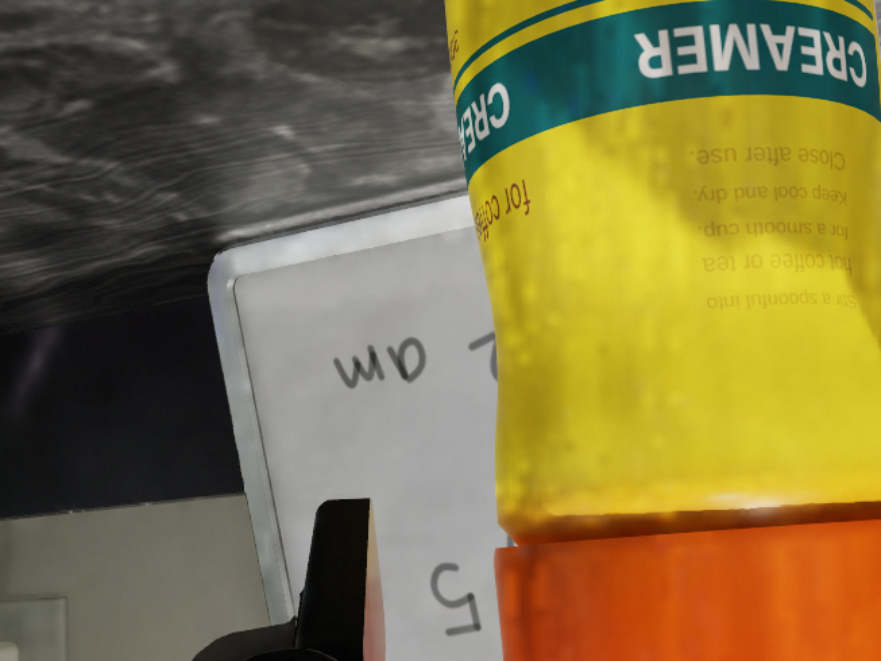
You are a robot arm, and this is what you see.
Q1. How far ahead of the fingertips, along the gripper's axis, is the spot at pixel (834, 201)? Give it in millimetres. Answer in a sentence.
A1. The gripper's remaining advance to be level with the spot at pixel (834, 201) is 15 mm.

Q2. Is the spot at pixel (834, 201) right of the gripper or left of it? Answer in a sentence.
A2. In the photo, the spot at pixel (834, 201) is found to the right of the gripper.

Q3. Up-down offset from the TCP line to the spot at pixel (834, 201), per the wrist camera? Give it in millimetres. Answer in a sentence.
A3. In the wrist view, the vertical jog that puts the tool tip in line with the spot at pixel (834, 201) is 38 mm up.

